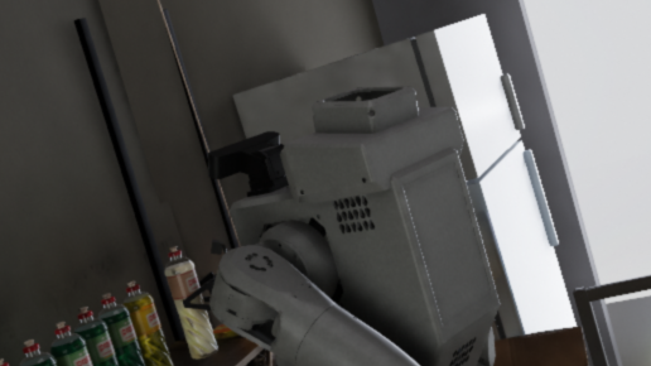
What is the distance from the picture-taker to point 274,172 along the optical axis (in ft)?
6.076

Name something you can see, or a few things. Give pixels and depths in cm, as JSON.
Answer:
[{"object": "white dish soap bottle", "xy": [188, 284], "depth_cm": 216.7}]

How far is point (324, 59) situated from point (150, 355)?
6.646 ft

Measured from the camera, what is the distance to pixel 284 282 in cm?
163.1

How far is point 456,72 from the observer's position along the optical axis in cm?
298.9

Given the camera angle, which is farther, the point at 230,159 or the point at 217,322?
the point at 217,322

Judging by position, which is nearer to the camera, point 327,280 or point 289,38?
point 327,280

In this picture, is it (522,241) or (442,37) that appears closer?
(442,37)

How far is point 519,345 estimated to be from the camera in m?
2.987

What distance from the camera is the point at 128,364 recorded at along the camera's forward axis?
6.676 ft

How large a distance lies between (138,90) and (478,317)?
4.260 feet

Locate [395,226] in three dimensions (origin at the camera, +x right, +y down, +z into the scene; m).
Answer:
(0.108, 0.067, 1.620)

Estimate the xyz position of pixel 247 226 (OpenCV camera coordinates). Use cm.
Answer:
(-13.6, 7.6, 183.4)

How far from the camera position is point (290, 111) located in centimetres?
309.4

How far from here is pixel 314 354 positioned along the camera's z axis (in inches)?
61.91

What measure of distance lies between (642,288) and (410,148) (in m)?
0.491

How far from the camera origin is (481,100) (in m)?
3.169

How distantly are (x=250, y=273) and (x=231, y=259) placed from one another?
0.136ft
